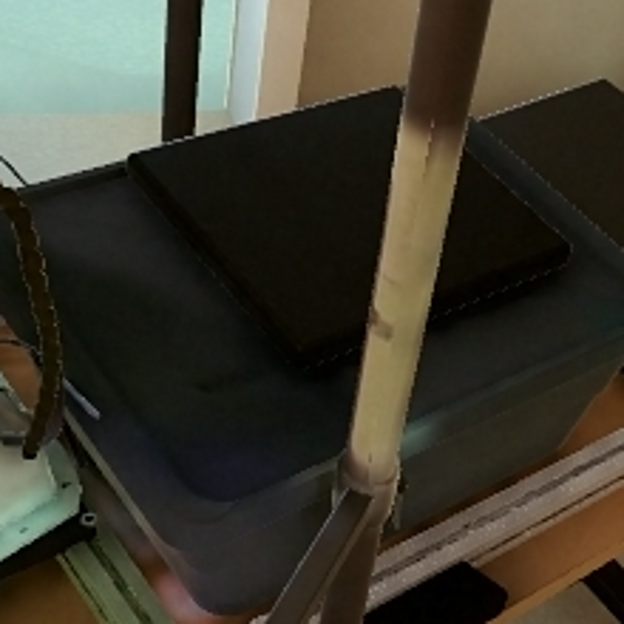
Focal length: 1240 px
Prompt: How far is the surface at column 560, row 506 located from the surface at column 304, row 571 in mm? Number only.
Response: 439

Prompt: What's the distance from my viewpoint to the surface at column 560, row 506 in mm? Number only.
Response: 1136

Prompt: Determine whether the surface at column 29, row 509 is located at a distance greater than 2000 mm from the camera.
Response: No.

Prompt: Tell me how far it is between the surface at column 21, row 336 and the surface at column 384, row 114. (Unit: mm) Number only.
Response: 419

